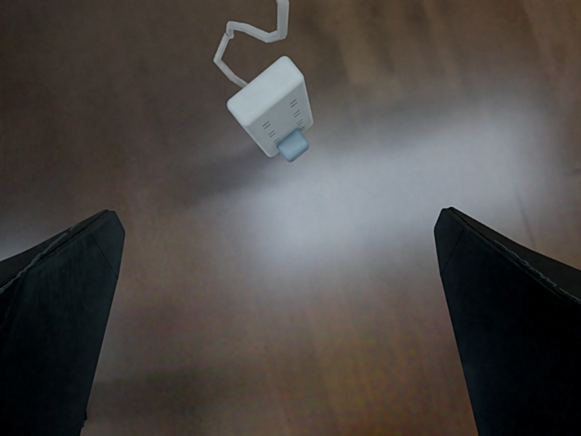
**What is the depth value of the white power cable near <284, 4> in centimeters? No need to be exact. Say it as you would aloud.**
thirty-one centimetres

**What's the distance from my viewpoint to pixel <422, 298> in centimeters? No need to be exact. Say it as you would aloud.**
seventy-eight centimetres

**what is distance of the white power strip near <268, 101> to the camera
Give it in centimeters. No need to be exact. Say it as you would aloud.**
forty-nine centimetres

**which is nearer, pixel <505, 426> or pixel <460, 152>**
pixel <505, 426>

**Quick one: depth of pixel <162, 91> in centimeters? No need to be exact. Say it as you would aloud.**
eighty centimetres

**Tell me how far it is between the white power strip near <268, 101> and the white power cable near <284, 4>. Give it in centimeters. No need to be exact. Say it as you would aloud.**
nineteen centimetres

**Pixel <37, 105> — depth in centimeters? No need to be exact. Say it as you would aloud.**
seventy-nine centimetres

